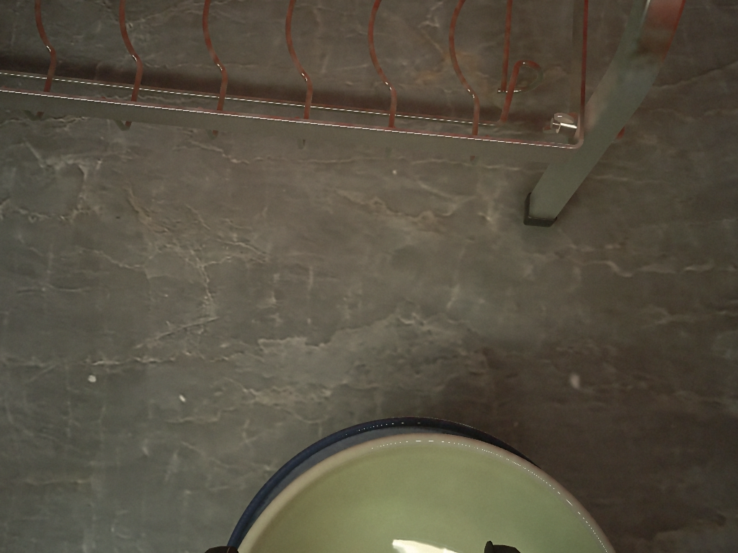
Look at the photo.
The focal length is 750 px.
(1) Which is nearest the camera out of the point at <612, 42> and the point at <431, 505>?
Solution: point at <431, 505>
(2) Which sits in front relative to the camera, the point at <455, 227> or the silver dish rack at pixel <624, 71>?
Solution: silver dish rack at pixel <624, 71>
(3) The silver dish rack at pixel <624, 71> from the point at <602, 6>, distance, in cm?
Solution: 16.5
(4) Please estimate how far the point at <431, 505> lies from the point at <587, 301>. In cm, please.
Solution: 12.9
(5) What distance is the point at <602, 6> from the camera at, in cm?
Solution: 37.1
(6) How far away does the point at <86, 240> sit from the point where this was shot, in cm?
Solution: 32.8
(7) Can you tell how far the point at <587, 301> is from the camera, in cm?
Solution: 33.1
